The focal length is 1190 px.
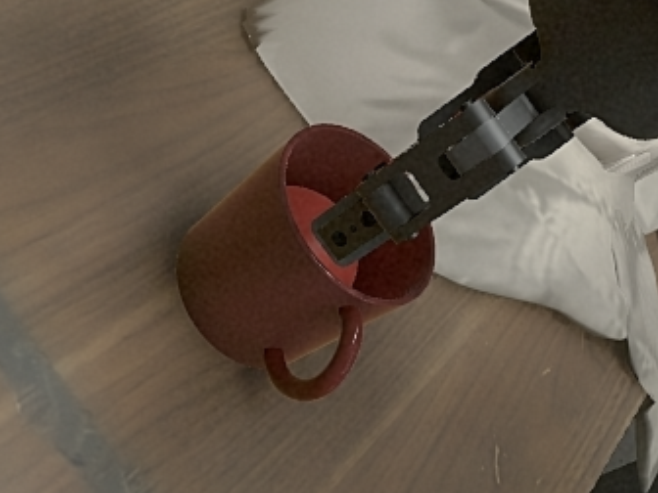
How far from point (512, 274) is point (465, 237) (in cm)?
3.9

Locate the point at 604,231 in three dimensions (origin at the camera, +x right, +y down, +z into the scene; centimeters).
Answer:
(16.8, -0.9, 71.4)

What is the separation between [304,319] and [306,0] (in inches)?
8.11

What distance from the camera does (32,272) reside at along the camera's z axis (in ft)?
1.567

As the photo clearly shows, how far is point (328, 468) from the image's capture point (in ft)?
1.744

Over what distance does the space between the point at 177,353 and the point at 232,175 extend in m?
0.106

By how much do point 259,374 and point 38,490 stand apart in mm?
121

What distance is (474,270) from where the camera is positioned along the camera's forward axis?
0.649m

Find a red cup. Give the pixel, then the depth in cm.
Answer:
(253, 306), 49.2 cm

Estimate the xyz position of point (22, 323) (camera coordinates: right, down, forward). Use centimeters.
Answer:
(-11.6, 2.9, 46.5)

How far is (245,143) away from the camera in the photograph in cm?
59.1

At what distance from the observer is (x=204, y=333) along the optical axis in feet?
1.692

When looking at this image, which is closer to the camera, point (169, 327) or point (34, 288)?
point (34, 288)

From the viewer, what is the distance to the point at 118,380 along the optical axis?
0.481 meters

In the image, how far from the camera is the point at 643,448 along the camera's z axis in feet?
2.448

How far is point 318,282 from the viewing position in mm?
468
